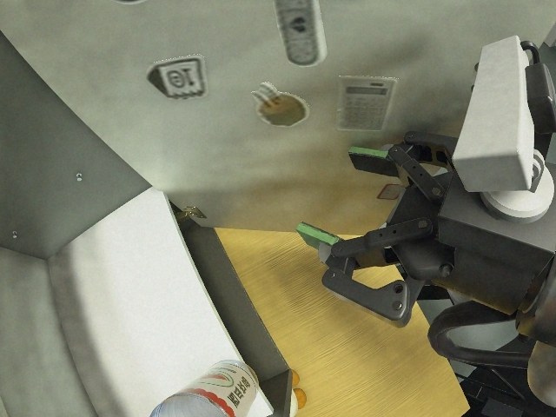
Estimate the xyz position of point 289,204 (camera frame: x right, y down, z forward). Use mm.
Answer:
(17, -6, 381)

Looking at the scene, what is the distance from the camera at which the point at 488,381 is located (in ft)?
2.764

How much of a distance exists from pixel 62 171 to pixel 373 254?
34.7cm

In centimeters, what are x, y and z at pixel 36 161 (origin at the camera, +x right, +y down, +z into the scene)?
(-27.7, -5.4, 20.3)

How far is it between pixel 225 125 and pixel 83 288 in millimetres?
354

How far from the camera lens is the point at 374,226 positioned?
45.4 cm

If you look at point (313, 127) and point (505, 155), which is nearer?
point (505, 155)

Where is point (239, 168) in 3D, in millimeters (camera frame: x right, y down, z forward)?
(-43, -44, 285)

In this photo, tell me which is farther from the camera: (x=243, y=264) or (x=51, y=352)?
(x=243, y=264)

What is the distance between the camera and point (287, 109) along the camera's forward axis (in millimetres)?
185

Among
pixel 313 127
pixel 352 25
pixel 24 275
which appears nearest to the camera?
pixel 352 25

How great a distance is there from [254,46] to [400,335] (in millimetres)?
680

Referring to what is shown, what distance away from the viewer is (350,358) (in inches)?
21.68

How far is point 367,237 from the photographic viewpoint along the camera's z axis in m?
0.157

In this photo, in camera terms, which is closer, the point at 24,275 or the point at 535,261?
the point at 535,261

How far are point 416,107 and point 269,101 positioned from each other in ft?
0.360

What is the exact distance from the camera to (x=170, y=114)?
0.641ft

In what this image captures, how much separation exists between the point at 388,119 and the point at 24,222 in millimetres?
471

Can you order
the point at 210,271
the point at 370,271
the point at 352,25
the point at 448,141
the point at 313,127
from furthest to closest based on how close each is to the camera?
the point at 370,271, the point at 210,271, the point at 313,127, the point at 448,141, the point at 352,25

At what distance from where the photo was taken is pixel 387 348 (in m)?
0.548

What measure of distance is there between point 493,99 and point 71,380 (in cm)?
53.7

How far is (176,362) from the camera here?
28.3 cm

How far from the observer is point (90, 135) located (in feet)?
0.758
